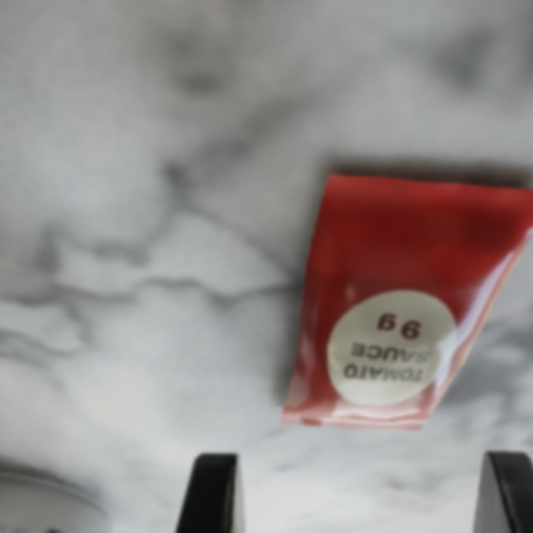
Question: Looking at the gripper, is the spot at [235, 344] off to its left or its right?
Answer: left

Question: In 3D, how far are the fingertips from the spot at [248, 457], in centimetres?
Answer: about 3.8 centimetres

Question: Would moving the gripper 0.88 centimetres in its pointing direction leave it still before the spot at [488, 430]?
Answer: yep

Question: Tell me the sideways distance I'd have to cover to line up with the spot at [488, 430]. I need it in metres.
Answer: 0.027 metres right

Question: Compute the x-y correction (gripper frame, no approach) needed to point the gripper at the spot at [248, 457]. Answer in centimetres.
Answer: 2.1 centimetres left; 1.9 centimetres down

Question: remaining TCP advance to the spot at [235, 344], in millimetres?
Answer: about 8 millimetres

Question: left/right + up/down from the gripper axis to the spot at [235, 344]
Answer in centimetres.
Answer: 2.0 centimetres left; 2.2 centimetres up

